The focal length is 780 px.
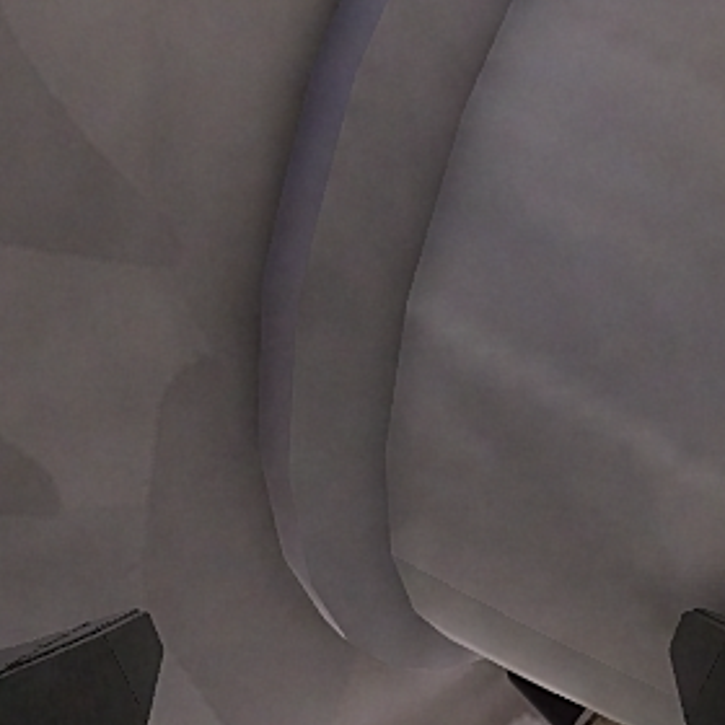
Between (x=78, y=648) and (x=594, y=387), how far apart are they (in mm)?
83

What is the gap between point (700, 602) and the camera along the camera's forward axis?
4.65 inches

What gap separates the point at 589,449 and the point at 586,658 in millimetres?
57

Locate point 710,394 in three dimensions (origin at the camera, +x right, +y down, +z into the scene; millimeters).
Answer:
(50, 5, 105)

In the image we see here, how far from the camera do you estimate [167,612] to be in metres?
0.158

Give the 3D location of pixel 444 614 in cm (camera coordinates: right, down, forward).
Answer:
(1.9, 6.2, 18.4)

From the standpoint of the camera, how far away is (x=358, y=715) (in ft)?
0.840

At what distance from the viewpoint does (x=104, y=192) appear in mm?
103

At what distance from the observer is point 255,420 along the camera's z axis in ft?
0.484

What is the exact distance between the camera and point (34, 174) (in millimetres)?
95

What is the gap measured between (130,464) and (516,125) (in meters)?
0.085

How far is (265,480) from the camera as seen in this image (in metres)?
0.158

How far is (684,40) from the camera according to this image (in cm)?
9.9

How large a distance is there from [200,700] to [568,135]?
158 millimetres

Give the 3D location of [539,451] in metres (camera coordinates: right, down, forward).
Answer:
(0.029, 0.015, 0.127)

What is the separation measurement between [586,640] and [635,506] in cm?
4.1

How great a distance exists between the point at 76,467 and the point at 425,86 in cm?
8.3

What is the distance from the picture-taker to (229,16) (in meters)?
0.102
